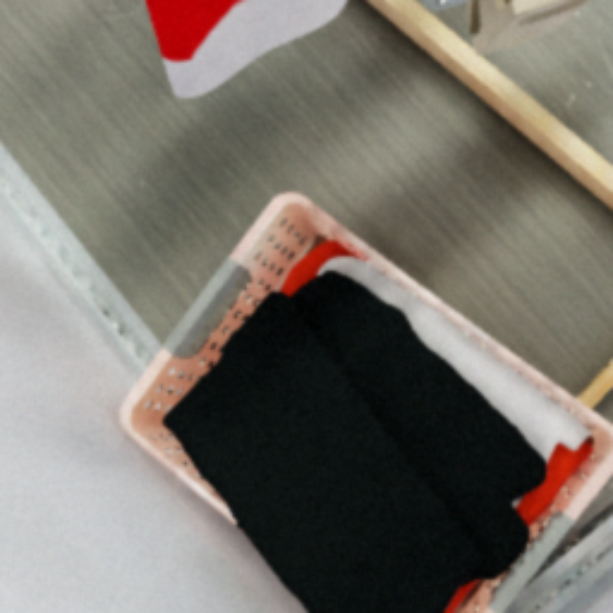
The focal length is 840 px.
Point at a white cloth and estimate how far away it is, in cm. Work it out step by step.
Pixel: (518, 405)
Opposite edges: (336, 258), (574, 449)
Size in the image = √((574 − 336)² + (449 − 258)²) = 305 px
Physical size ≈ 21.6 cm
Depth = focal length × physical size ÷ size in the image = 840 × 21.6 ÷ 305 = 59.5 cm
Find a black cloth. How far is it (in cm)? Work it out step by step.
Pixel: (326, 410)
Opposite edges: (230, 335), (471, 581)
Size in the image = √((471 − 230)² + (581 − 335)²) = 344 px
Physical size ≈ 24.0 cm
Depth = focal length × physical size ÷ size in the image = 840 × 24.0 ÷ 344 = 58.6 cm
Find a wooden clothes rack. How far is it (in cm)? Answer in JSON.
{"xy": [504, 96], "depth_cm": 61.0}
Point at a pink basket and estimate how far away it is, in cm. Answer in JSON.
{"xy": [298, 207], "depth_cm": 58.9}
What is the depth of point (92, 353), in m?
0.66
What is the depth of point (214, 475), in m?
0.58
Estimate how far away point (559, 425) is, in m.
0.57
